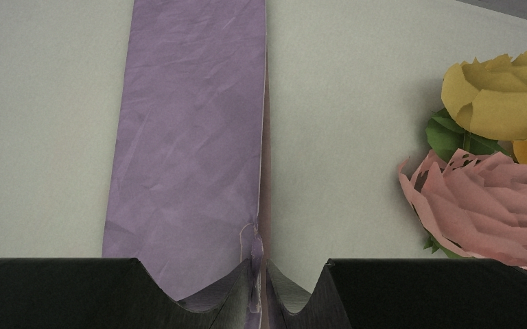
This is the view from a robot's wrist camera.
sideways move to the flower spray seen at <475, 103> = Right 13cm
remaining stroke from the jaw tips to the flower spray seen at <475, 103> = 4cm
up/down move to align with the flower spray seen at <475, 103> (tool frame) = Up 8cm
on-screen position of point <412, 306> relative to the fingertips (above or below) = Below
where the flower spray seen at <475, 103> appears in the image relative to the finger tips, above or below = Above
